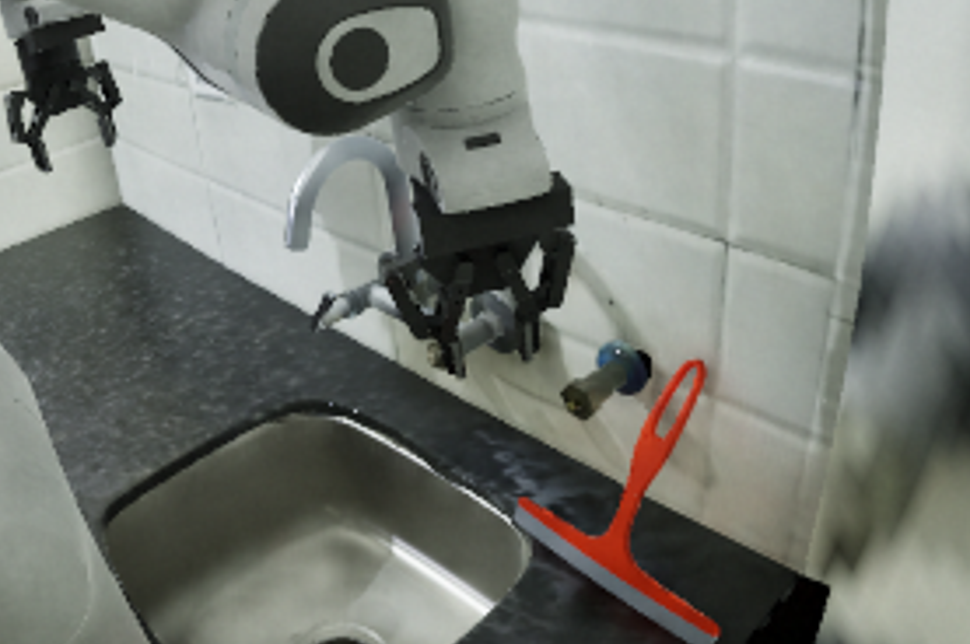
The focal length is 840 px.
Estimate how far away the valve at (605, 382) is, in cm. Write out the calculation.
Real size ≈ 8.5 cm
Endpoints: (572, 416), (639, 350)
Size in the image = √((639 - 572)² + (416 - 350)²) = 94 px
Distance = focal length × real size / size in the image = 840 × 8.5 / 94 = 76.0 cm
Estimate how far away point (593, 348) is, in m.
0.80
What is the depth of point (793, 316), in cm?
62.0
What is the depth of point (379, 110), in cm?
43.1
